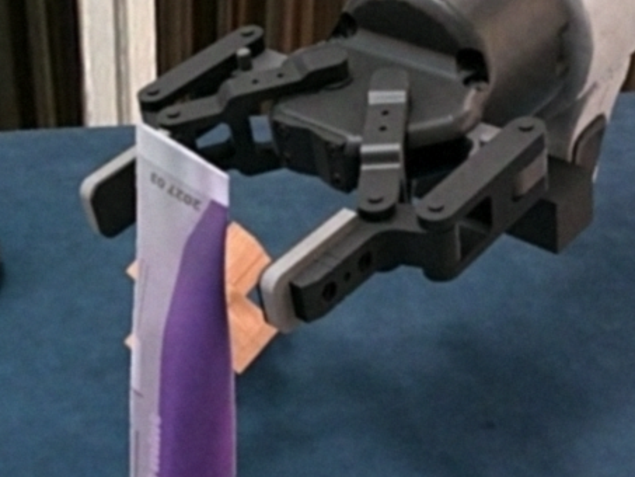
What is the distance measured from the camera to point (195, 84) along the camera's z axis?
1.429ft

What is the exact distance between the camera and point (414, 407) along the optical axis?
52.5 cm

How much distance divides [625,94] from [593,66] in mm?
448

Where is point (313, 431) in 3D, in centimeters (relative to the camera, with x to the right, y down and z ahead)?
(-0.2, 8.1, 50.7)

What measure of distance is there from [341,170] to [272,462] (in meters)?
0.146

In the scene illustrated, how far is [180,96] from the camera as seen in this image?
1.417 ft

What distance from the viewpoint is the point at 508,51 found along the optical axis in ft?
1.350

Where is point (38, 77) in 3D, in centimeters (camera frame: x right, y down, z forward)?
(-21.7, -12.5, 93.3)

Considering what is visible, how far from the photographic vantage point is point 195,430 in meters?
0.378

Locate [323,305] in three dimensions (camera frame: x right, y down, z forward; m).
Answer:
(0.002, 0.019, 0.351)

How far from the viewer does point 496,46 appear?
1.341 feet

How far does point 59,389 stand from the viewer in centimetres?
52.6

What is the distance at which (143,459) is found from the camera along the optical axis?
1.294ft

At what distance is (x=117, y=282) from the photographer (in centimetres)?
60.9
